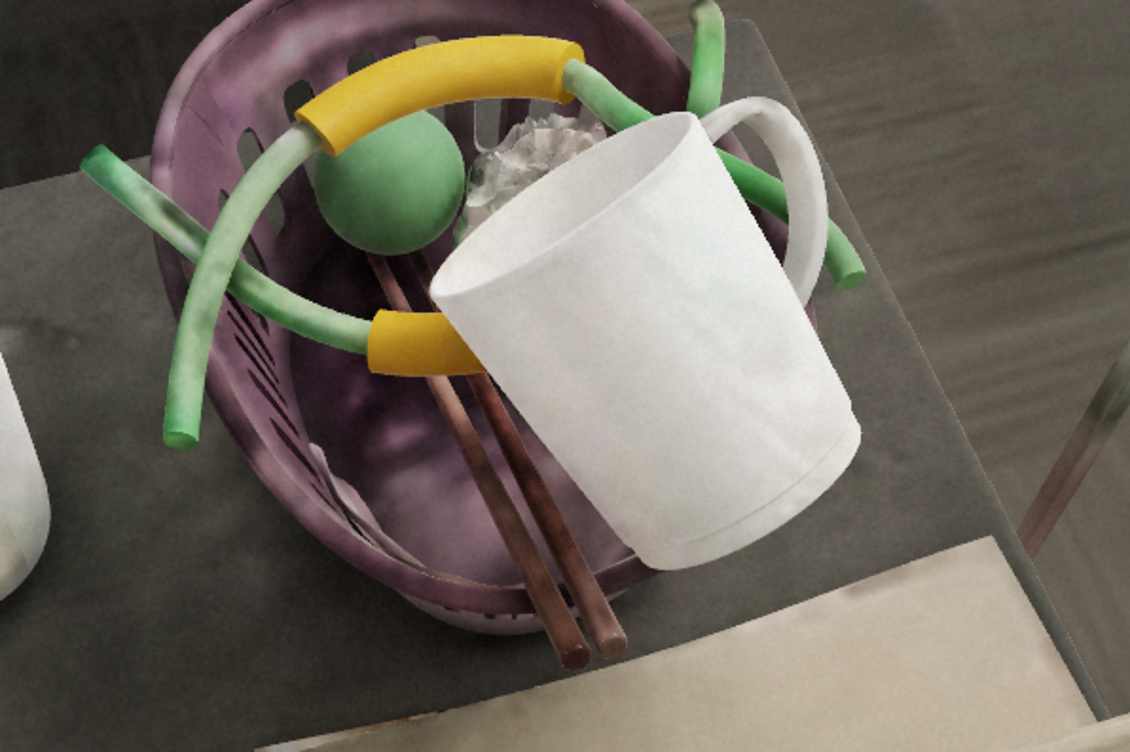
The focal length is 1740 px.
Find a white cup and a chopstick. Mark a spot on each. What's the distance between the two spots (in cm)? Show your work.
White cup: at (700, 404), depth ≈ 37.6 cm
Chopstick: at (575, 658), depth ≈ 38.9 cm
Gap in the image plane ≈ 6.3 cm
Depth gap = 38.9 - 37.6 = 1.3 cm
Straight-line distance = sqrt(gap in the image plane^2 + depth gap^2) = sqrt(6.3^2 + 1.3^2) = 6.4 cm
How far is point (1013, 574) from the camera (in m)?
0.511
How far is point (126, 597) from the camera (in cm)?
51.5
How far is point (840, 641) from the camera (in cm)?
50.2
